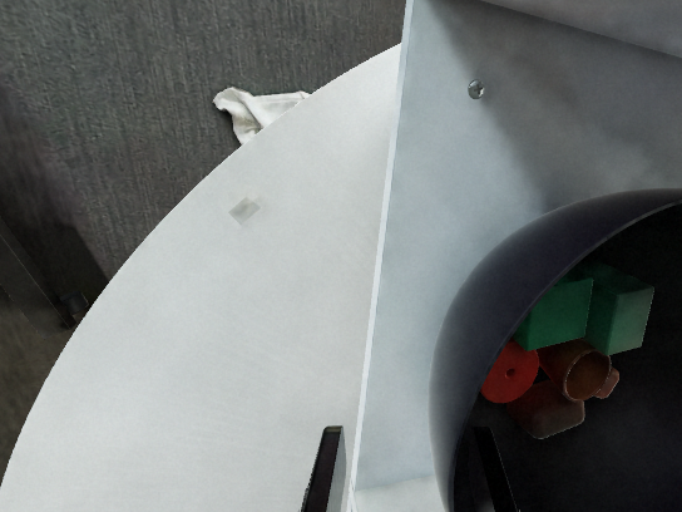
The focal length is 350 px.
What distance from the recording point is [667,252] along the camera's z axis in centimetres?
15.0

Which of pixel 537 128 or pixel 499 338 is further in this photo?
pixel 537 128

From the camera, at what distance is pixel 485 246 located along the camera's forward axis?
15.9cm

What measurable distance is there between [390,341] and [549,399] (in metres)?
0.090

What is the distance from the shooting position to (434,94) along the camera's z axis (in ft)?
0.428

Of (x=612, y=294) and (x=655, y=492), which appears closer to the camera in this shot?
(x=612, y=294)

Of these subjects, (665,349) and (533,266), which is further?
(665,349)

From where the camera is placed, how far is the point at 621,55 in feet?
0.438

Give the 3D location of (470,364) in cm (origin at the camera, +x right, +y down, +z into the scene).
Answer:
(4.0, 3.1, 10.2)

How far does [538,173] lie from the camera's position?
0.149 meters

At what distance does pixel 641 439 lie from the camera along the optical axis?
0.574ft

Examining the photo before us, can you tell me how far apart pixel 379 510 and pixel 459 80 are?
208mm

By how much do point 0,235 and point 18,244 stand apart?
36 mm

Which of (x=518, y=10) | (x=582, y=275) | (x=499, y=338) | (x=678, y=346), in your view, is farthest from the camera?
(x=678, y=346)

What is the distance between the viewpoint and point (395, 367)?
175mm

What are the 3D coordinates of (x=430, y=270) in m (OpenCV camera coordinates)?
(0.045, 0.006, 0.159)

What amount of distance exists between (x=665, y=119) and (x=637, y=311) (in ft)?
0.330

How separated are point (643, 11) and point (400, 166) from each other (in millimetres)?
106

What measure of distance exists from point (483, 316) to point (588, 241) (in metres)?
0.038

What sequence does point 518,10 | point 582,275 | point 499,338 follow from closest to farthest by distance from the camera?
point 499,338 < point 518,10 < point 582,275

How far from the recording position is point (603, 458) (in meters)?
0.180

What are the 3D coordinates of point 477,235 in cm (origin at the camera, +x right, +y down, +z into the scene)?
(6.7, -1.0, 15.6)

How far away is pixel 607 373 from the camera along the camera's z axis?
16.5cm
